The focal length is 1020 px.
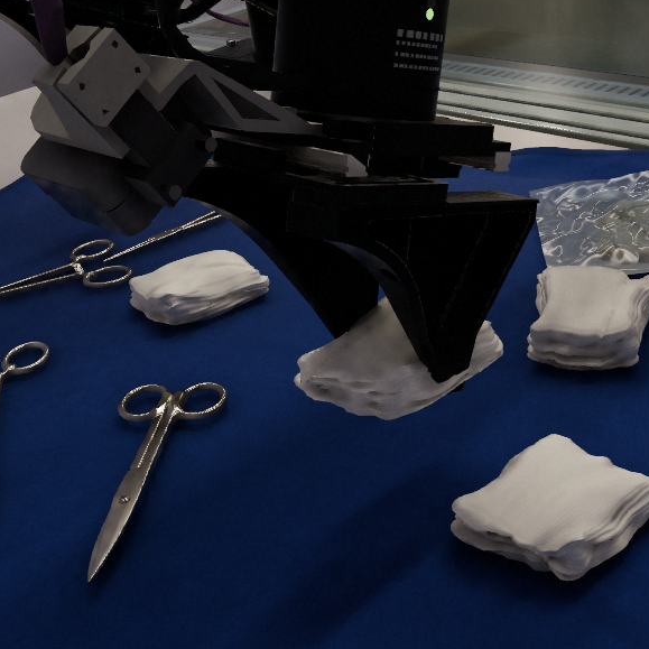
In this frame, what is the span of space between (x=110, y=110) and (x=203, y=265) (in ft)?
1.10

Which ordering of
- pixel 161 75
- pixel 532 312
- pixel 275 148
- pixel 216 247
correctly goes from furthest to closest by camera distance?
pixel 216 247, pixel 532 312, pixel 275 148, pixel 161 75

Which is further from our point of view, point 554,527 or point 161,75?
point 554,527

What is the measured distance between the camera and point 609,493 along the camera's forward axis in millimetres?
377

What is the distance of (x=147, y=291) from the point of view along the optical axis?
1.905 feet

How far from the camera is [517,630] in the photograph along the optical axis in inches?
13.78

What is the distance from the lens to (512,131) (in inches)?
31.25

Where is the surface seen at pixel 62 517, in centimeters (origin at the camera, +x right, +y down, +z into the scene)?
(-11.2, 8.3, 43.9)

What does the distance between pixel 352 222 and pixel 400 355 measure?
90 millimetres

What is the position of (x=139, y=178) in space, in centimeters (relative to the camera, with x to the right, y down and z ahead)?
(-5.0, -3.9, 27.5)

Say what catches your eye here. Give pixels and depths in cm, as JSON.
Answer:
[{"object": "silver scissors", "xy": [142, 472], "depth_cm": 44.6}]

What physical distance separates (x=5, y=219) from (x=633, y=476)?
1.762ft

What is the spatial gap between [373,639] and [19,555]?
15.7 centimetres

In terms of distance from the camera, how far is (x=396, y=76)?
32.1cm

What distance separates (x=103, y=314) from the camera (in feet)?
1.98

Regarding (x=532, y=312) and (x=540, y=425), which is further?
(x=532, y=312)

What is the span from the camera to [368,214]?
0.982 ft

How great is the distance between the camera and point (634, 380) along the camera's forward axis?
471 mm
